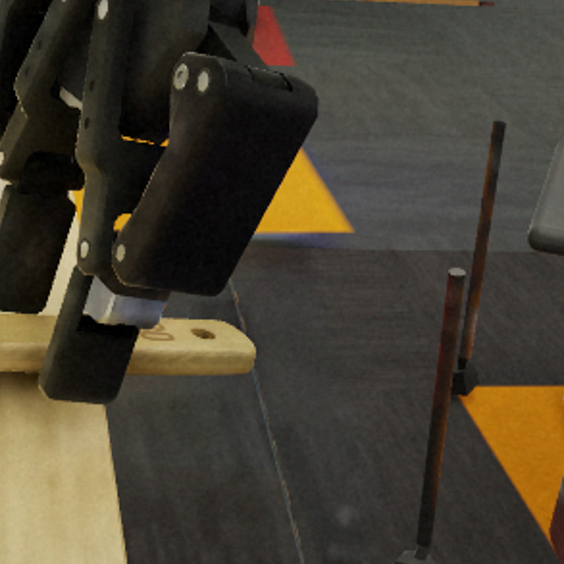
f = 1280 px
Question: From the camera, how far is point <297, 478>? Measure in feet. A rough figure will do.
Answer: 6 ft

Question: Report the depth value at point <174, 428>. Measure in feet. A rough figure will do.
Answer: 6 ft

Question: Is it the case that point <345, 308> is closer to the camera than point <181, 253>? Write 1 for yes and 0 for no.
Answer: 0

Question: Is point <20, 128> nearer the camera than point <255, 428>, or is it the reverse?
Answer: point <20, 128>

Question: So how far away from us is point <178, 77> in this picture? Measure in feet. A rough figure will do.
Answer: 1 ft

